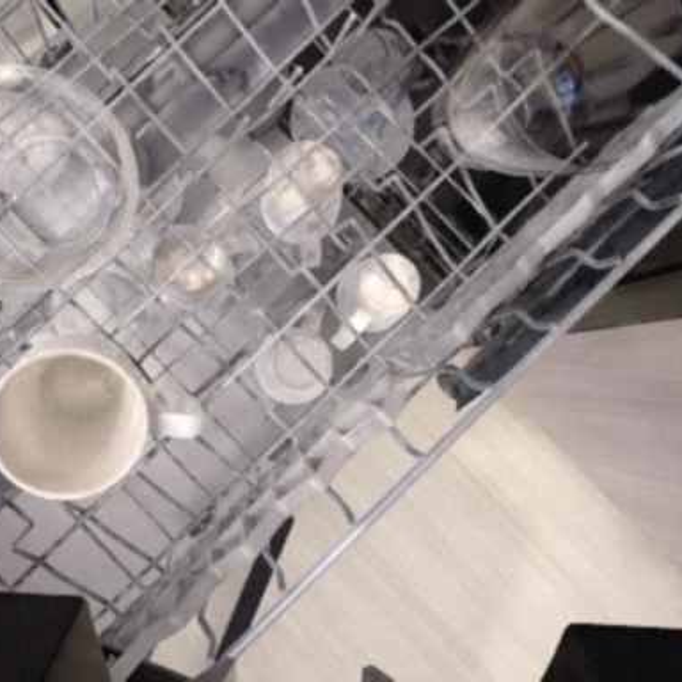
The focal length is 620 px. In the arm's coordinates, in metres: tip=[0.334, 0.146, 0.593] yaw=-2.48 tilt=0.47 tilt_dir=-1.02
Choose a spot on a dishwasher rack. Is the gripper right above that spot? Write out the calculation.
Dishwasher rack: at (229, 86)
Where the gripper would land: (271, 438)
Error right in the image ≈ -0.044 m
Error up in the image ≈ 0.277 m
Image right, in the arm's axes = (cos(yaw), sin(yaw)) = (cos(-2.48), sin(-2.48)) = (-0.789, -0.614)
Image up, in the arm's axes = (-sin(yaw), cos(yaw)) = (0.614, -0.789)
Move = error right × image right + error up × image up = -0.044 × (-0.789, -0.614) + 0.277 × (0.614, -0.789) = (0.205, -0.192) m
Target = tip + move = (0.334, 0.146) + (0.205, -0.192) = (0.539, -0.046) m
Length of the move = √(0.205² + (-0.192)²) = 0.281 m
Lined up (within 0.02 m)? 0.281 ≥ 0.02, so no
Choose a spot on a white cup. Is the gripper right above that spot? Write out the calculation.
White cup: at (50, 439)
Where the gripper would land: (271, 438)
Error right in the image ≈ -0.129 m
Error up in the image ≈ 0.032 m
Image right, in the arm's axes = (cos(yaw), sin(yaw)) = (cos(-2.48), sin(-2.48)) = (-0.789, -0.614)
Image up, in the arm's axes = (-sin(yaw), cos(yaw)) = (0.614, -0.789)
Move = error right × image right + error up × image up = -0.129 × (-0.789, -0.614) + 0.032 × (0.614, -0.789) = (0.121, 0.054) m
Target = tip + move = (0.334, 0.146) + (0.121, 0.054) = (0.455, 0.200) m
Length of the move = √(0.121² + 0.054²) = 0.133 m
Lined up (within 0.02 m)? 0.133 ≥ 0.02, so no
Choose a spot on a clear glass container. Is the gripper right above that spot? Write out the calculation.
Clear glass container: at (6, 173)
Where the gripper would land: (271, 438)
Error right in the image ≈ -0.158 m
Error up in the image ≈ 0.178 m
Image right, in the arm's axes = (cos(yaw), sin(yaw)) = (cos(-2.48), sin(-2.48)) = (-0.789, -0.614)
Image up, in the arm's axes = (-sin(yaw), cos(yaw)) = (0.614, -0.789)
Move = error right × image right + error up × image up = -0.158 × (-0.789, -0.614) + 0.178 × (0.614, -0.789) = (0.234, -0.043) m
Target = tip + move = (0.334, 0.146) + (0.234, -0.043) = (0.568, 0.103) m
Length of the move = √(0.234² + (-0.043)²) = 0.238 m
Lined up (within 0.02 m)? 0.238 ≥ 0.02, so no
